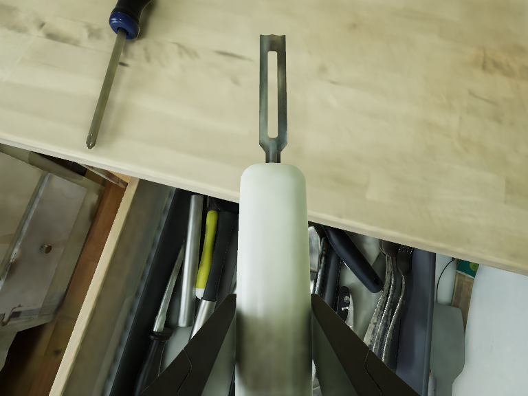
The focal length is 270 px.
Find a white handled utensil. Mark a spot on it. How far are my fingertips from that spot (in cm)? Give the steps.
Where the fingertips would meet: at (267, 303), depth: about 11.4 cm
White handled utensil: at (279, 214), depth: about 10.2 cm
Forward = object depth - fingertip depth = 10.2 - 11.4 = -1.2 cm
Right of the fingertips: about 0.4 cm
Down from the fingertips: about -3.8 cm
Straight-line distance = sqrt(forward^2 + right^2 + down^2) = sqrt((-1.2)^2 + 0.4^2 + (-3.8)^2) = 4.0 cm
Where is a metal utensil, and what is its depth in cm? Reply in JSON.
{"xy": [191, 235], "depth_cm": 34.6}
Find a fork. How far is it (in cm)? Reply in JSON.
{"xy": [390, 347], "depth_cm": 34.1}
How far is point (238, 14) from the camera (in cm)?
24.0
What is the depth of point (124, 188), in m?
1.11
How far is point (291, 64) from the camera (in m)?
0.23
